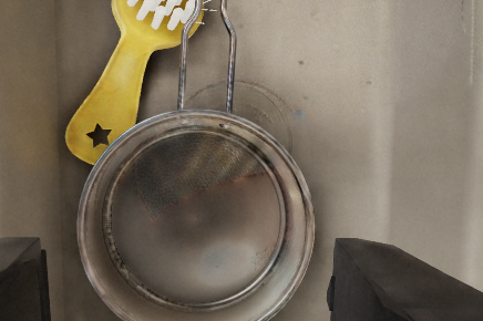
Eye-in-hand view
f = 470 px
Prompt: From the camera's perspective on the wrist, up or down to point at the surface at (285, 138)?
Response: up

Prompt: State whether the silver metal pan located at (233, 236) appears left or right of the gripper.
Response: right

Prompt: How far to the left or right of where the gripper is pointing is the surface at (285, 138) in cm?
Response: 3.9cm right

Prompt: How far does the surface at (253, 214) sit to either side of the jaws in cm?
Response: 2.3cm right

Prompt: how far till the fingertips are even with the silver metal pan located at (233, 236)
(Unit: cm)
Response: 13.0cm

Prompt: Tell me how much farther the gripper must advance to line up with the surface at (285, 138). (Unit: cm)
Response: 14.0cm

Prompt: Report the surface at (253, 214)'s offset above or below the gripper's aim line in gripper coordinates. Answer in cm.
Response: 1.9cm down

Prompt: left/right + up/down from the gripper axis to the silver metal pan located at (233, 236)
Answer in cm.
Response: 1.4cm right; 2.9cm down

